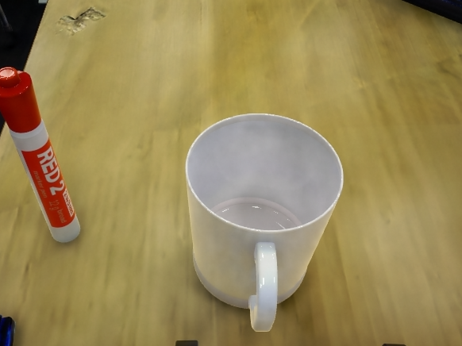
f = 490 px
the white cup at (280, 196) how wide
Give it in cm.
6.7 centimeters
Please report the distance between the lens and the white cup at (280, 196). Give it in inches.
11.3 inches
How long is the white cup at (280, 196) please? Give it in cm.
10.2 centimeters
